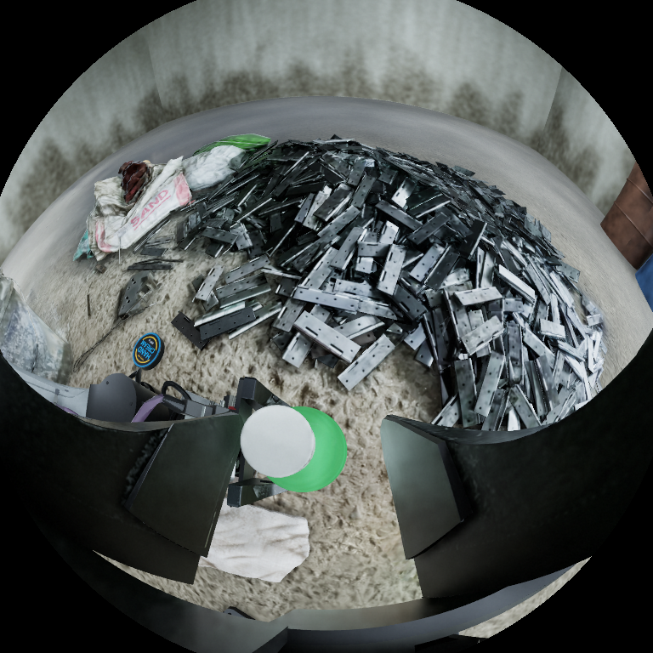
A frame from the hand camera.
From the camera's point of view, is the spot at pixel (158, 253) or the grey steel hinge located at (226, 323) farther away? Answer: That's the spot at pixel (158, 253).
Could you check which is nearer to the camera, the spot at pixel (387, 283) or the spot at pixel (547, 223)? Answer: Pretty sure it's the spot at pixel (387, 283).
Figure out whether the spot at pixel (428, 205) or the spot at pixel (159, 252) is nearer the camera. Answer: The spot at pixel (428, 205) is closer to the camera.
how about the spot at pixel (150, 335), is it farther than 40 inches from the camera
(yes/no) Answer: No
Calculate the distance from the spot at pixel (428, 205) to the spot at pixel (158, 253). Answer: Close to 31.4 inches.
